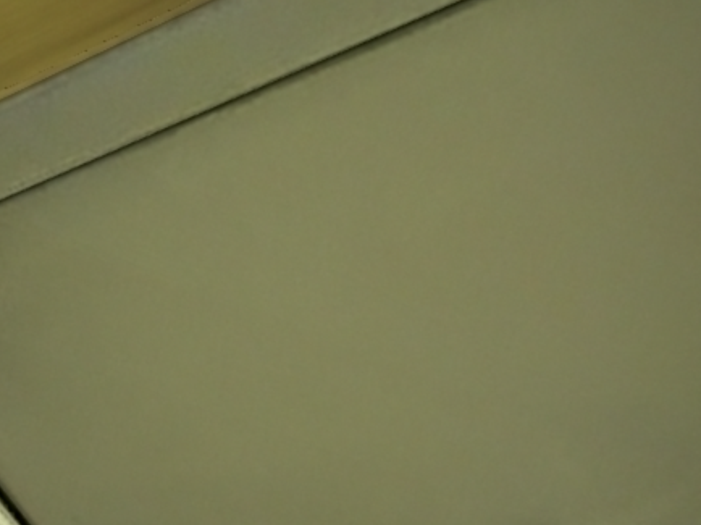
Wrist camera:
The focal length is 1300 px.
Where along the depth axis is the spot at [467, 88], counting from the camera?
About 20.0cm.
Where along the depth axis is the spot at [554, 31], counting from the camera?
About 19.3cm.
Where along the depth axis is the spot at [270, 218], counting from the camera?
About 21.7cm.
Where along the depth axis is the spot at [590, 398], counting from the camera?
About 22.9cm.
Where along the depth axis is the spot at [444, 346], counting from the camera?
About 22.7cm.
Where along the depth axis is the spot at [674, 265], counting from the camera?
About 21.2cm.
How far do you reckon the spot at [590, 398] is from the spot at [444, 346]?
About 2.7cm.
